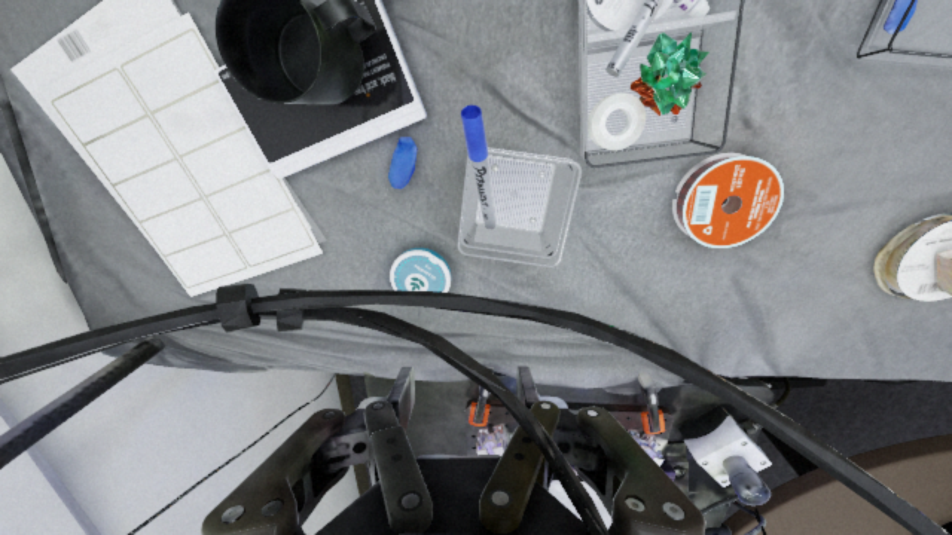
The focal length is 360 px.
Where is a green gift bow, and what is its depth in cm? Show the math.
Location: (665, 48)
Endpoints: (647, 55), (694, 84)
Size in pixels = sqrt((694 - 647)^2 + (84 - 55)^2) = 55 px
True size: about 5.1 cm
Distance = focal length * true size / size in pixels = 360 * 5.1 / 55 = 33.4 cm
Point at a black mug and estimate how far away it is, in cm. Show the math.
Location: (320, 67)
Endpoints: (219, 52), (361, 52)
Size in pixels = 361 - 219 = 142 px
True size: about 11.4 cm
Distance = focal length * true size / size in pixels = 360 * 11.4 / 142 = 28.9 cm
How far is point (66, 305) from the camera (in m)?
0.518
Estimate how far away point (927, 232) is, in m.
0.386
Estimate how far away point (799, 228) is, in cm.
41.5
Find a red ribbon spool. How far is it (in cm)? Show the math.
Location: (698, 211)
Endpoints: (694, 165), (761, 232)
Size in pixels = sqrt((761 - 694)^2 + (232 - 165)^2) = 95 px
True size: about 10.4 cm
Distance = focal length * true size / size in pixels = 360 * 10.4 / 95 = 39.4 cm
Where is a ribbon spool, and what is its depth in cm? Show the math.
Location: (908, 269)
Endpoints: (913, 222), (913, 298)
Size in pixels = 298 - 222 = 76 px
True size: about 9.0 cm
Distance = focal length * true size / size in pixels = 360 * 9.0 / 76 = 42.6 cm
